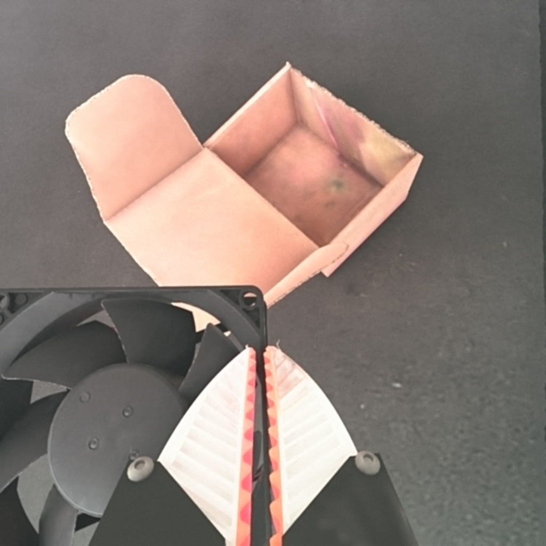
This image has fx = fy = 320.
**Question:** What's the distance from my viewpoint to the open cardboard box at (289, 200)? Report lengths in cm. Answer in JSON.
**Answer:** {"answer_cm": 38.2}

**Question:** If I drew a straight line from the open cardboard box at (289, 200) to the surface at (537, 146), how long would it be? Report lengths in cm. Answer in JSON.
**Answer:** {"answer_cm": 27.4}

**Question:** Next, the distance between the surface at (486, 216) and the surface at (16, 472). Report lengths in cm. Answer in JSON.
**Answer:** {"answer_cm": 40.5}

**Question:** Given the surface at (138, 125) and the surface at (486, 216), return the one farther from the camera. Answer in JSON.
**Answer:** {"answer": "surface at (486, 216)"}

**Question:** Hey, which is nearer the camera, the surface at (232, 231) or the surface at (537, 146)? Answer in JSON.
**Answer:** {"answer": "surface at (232, 231)"}

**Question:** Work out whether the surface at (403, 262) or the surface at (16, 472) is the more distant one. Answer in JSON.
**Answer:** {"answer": "surface at (403, 262)"}

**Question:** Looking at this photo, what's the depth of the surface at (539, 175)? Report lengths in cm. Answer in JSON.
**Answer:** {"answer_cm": 33.5}

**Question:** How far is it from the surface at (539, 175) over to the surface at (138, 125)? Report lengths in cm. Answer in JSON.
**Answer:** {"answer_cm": 40.4}

